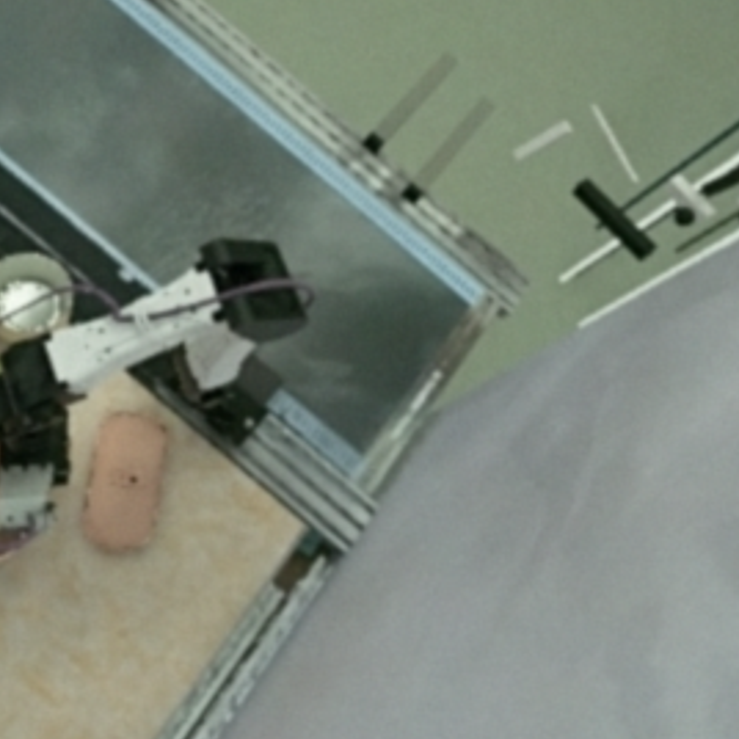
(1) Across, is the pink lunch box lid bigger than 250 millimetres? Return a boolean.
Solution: false
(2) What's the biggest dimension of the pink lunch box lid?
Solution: 192 millimetres
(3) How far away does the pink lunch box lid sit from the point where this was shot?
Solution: 1103 millimetres
